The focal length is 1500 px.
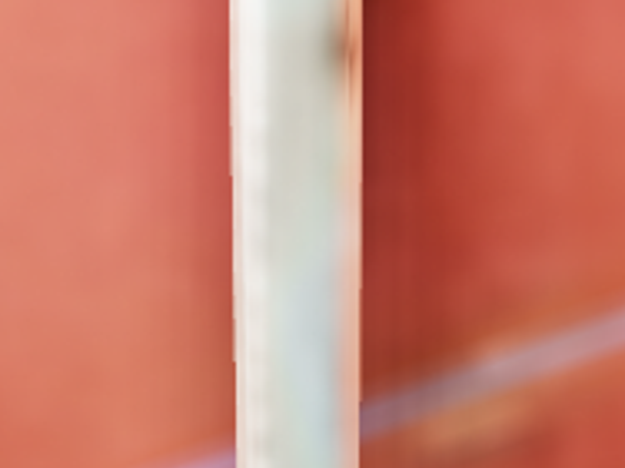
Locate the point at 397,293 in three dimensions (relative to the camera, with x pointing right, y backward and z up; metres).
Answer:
(0.007, -0.118, -0.005)

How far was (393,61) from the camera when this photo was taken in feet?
0.361

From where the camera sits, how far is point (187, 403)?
0.122 meters

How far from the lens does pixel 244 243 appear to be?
10.4 centimetres

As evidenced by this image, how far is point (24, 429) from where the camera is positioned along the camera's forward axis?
0.122 metres

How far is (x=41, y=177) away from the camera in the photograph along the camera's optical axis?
0.113 m

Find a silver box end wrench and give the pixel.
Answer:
(284, 230)

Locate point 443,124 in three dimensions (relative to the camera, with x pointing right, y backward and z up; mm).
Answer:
(10, -112, 8)

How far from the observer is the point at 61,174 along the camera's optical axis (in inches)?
4.46

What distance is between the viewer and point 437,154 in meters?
0.113

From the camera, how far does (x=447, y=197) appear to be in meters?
0.115
